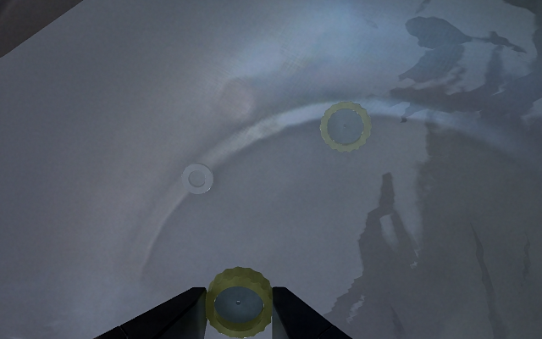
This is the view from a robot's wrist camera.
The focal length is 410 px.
1. Determine whether the spot at pixel (x=212, y=298) is positioned at a distance of less than 20 cm from the camera.
Yes
2. If I drew a straight line from the yellow ring cap at (x=242, y=275) to the spot at pixel (x=257, y=290), how long would it be, in centimetres?
About 0.6 cm
3. Tell me which of the spot at pixel (x=192, y=303) and the spot at pixel (x=339, y=334) is more distant from the lens.
The spot at pixel (x=192, y=303)
4. Does the camera see the spot at pixel (x=333, y=337) from a shorter distance than the spot at pixel (x=14, y=20)?
Yes
5. Checking: how far is the yellow ring cap at (x=242, y=275) from my camera right now, in centimetres?
About 11.7 cm
6. Any idea how far the spot at pixel (x=333, y=337) is from the spot at pixel (x=14, y=20), in centimetres?
About 12.7 cm
7. How far away from the viewer does the spot at pixel (x=214, y=296) sit, in centimetres?
About 11.7 cm
